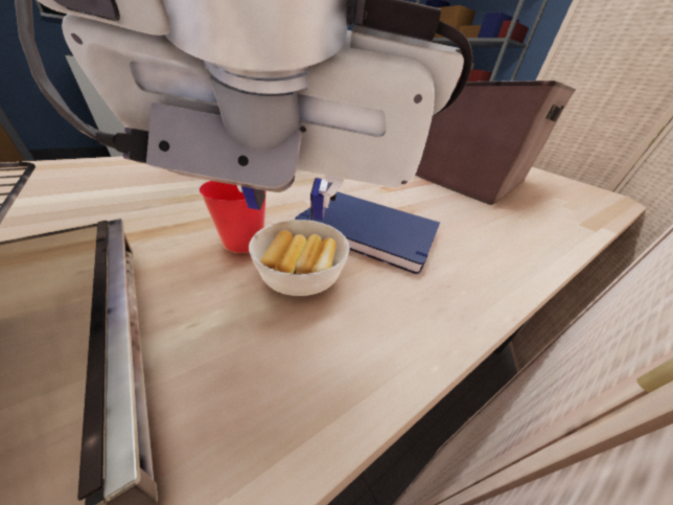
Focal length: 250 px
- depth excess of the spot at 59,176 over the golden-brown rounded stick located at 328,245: 19.2 cm.
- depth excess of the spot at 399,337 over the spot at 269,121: 11.3 cm.
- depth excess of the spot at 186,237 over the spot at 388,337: 11.6 cm.
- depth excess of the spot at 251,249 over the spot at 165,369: 6.3 cm.
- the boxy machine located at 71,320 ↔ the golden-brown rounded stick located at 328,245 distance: 22.5 cm.
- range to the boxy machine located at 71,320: 18.8 cm.
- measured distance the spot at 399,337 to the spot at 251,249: 18.4 cm.
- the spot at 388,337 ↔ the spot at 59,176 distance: 65.8 cm.
